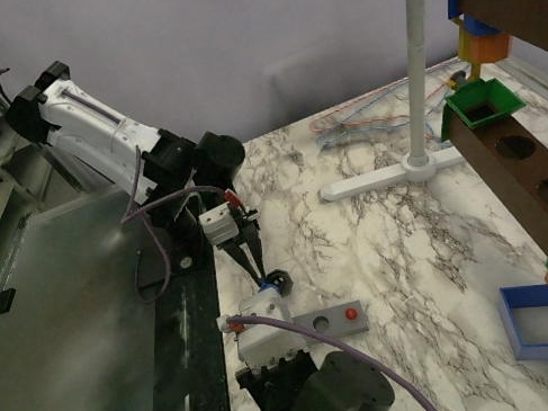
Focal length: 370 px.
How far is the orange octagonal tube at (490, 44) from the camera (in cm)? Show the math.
Real span ≈ 2.7 cm
Edges: (490, 34), (492, 63)
Span in pixels = √((492 − 490)² + (63 − 34)²) = 29 px
Depth = focal length × real span / span in pixels = 370 × 2.7 / 29 = 34.4 cm
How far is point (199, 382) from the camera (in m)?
0.593
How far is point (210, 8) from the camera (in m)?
0.785
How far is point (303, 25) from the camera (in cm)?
83.2
